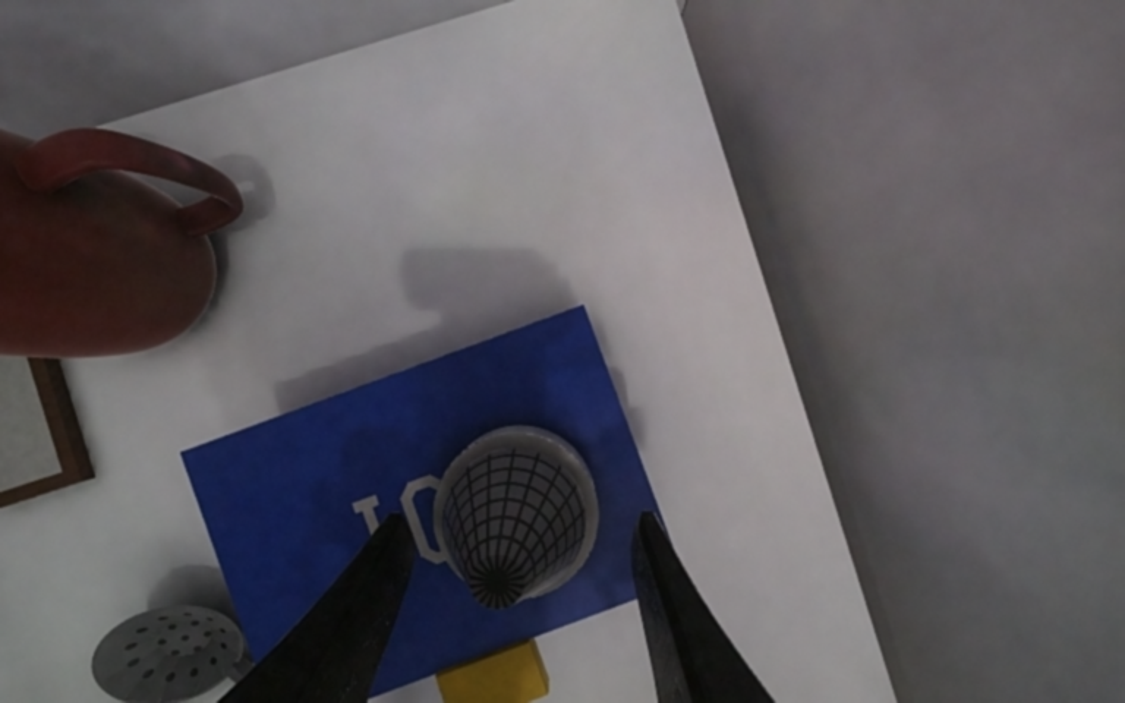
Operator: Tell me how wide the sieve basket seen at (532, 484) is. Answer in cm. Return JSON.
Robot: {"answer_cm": 6.1}
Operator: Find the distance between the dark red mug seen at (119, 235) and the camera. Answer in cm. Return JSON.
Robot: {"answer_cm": 14.1}
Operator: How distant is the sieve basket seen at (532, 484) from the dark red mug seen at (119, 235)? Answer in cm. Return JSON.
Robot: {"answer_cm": 19.8}
